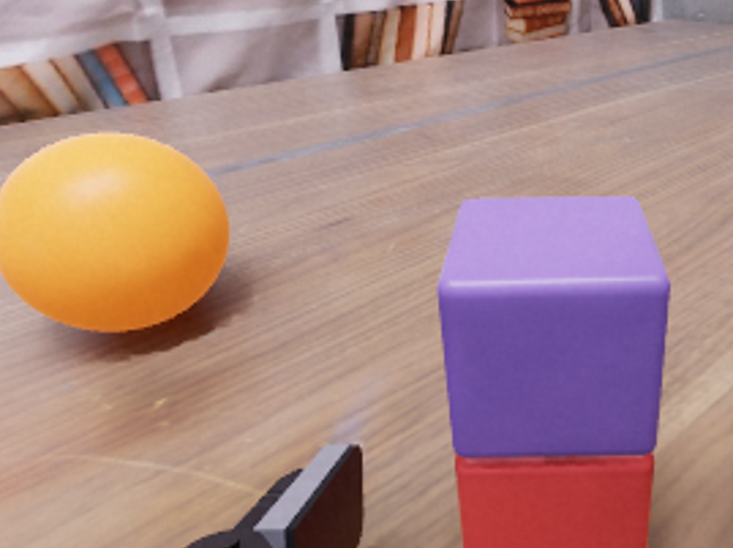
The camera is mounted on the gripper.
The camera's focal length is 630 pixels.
Camera-wise, the red block @ (519, 500) or the purple block @ (508, 287), which is closer? The purple block.
Find out if the orange ball @ (126, 208) is farther than 3.8 inches from the camera Yes.
Which is closer: point (644, 80), point (418, 366)? Point (418, 366).
What's the spatial distance between the red block @ (519, 500) and the purple block @ (508, 287)? 2.0 inches.
What distance separates the orange ball @ (126, 208) from point (159, 535)? 4.2 inches.
Estimate how far from the lens point (674, 363) is. 8.0 inches.
Estimate how far from the lens point (510, 205) is. 5.3 inches.
What is the distance between the camera and point (159, 535)? 7.3 inches.
